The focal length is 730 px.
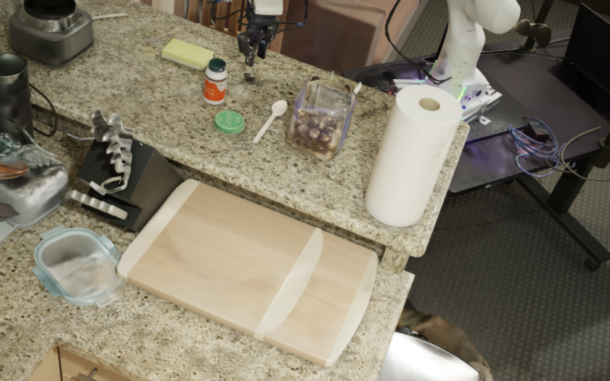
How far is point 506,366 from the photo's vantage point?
2539mm

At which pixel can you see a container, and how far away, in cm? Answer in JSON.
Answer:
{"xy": [321, 133], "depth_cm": 161.0}

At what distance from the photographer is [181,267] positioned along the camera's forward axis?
1.48m

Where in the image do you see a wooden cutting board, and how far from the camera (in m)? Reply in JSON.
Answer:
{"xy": [260, 248], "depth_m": 1.557}

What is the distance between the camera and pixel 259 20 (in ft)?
5.53

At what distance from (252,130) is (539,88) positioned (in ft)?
4.05

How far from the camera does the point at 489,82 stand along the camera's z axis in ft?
8.01

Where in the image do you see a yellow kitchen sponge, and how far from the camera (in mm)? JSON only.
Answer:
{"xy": [184, 49], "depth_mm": 1853}

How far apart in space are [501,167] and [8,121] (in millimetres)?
1348

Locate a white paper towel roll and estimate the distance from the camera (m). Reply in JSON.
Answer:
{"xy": [406, 152], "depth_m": 1.413}

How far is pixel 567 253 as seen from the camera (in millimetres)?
3008

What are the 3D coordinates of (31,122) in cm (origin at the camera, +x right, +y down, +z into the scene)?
(-62.6, -15.6, 166.4)

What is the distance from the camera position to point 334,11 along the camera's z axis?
8.986 feet

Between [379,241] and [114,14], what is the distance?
0.97 m

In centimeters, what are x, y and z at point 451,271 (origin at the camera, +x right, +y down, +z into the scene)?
(56.9, 31.4, 282.3)

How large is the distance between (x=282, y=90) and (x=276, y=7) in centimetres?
27.0

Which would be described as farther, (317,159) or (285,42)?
(285,42)

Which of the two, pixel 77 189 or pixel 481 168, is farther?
pixel 481 168

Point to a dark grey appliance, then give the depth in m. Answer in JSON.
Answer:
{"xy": [35, 25], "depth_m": 1.698}

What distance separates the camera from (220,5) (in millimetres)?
2378

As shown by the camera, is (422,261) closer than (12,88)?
No

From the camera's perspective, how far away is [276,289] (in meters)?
1.48
